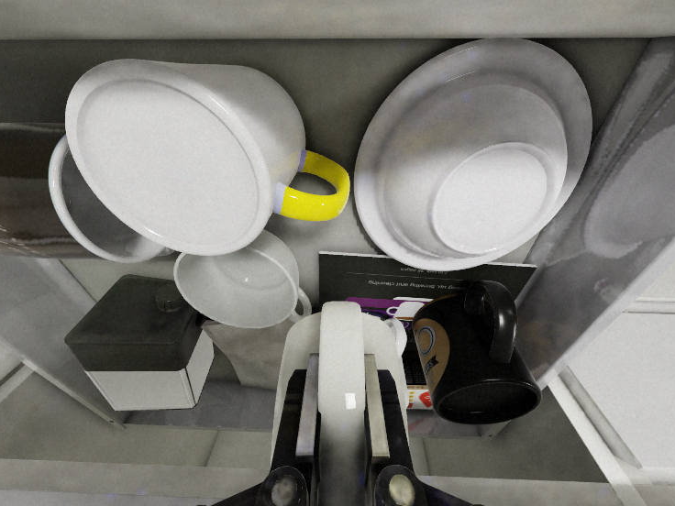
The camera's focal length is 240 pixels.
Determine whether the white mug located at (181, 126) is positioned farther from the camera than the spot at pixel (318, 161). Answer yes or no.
no
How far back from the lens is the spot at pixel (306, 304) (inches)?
9.7 inches
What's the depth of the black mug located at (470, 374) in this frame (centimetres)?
18.8 centimetres
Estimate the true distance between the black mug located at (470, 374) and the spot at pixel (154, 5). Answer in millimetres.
263 millimetres
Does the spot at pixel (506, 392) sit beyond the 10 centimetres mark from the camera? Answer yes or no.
yes
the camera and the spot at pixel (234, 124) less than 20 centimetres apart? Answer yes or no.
yes
